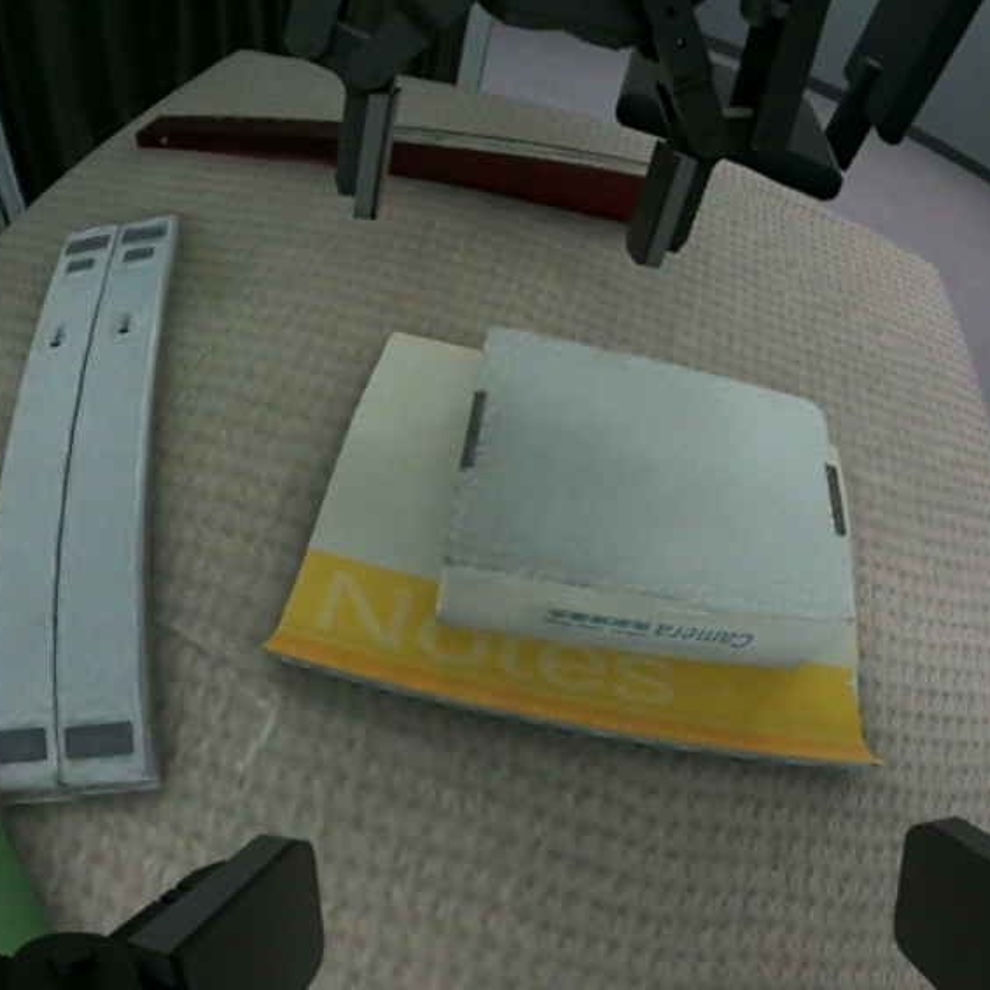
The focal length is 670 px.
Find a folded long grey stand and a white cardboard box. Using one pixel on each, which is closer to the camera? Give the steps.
Folded long grey stand: pixel (48, 581), depth: about 16.9 cm
White cardboard box: pixel (620, 445), depth: about 20.8 cm
Comparison: 16.9 < 20.8
Answer: folded long grey stand
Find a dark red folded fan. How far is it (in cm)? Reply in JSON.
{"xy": [581, 172], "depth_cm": 33.9}
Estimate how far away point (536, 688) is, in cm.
20.1
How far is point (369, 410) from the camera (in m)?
0.24
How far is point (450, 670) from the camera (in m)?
0.20
